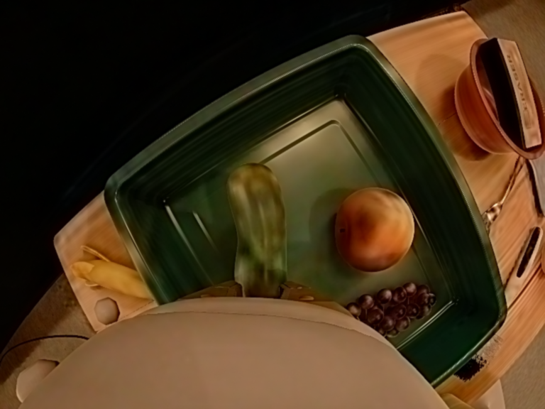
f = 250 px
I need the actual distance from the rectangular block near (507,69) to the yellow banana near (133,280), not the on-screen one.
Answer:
469 mm
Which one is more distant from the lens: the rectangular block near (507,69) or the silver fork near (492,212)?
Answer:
the silver fork
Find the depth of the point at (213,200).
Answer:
247 mm
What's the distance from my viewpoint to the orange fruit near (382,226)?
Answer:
169 mm
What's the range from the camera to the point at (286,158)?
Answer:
247 mm
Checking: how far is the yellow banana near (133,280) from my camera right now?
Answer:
225 mm
